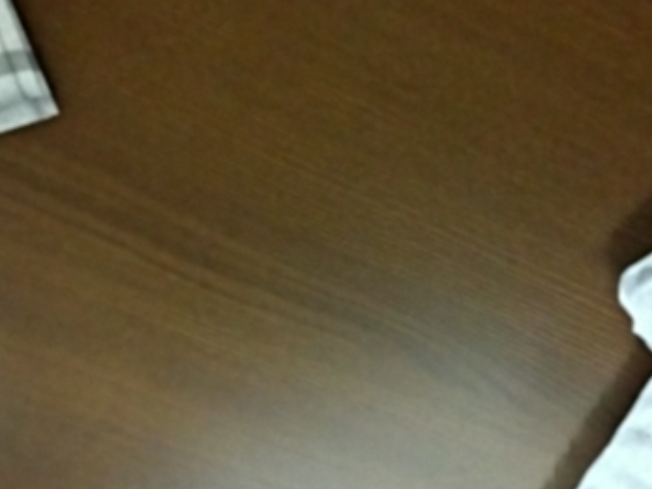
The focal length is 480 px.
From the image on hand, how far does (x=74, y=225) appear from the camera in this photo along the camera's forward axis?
0.752ft

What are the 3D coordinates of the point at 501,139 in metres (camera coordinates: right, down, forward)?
(0.077, -0.042, 0.230)

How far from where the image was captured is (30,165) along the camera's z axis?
22.5 cm

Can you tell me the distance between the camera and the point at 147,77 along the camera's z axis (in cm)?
22.1

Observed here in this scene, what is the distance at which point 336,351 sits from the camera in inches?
9.58

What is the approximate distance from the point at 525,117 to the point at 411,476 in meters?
0.19

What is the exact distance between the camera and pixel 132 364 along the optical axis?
0.789 ft

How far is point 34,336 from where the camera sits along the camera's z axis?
236 millimetres

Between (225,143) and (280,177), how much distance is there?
0.03 metres

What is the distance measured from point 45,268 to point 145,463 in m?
0.12

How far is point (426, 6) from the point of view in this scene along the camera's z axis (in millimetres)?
222

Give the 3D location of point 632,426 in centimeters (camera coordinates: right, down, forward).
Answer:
(15.8, 9.5, 23.6)

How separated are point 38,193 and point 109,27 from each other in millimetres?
77

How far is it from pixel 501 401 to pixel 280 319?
0.13 meters

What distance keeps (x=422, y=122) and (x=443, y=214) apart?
0.04 meters

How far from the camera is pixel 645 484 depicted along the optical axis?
0.23 metres

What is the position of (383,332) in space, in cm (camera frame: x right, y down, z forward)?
(2.9, 4.8, 24.3)

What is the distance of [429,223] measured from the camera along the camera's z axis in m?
0.23
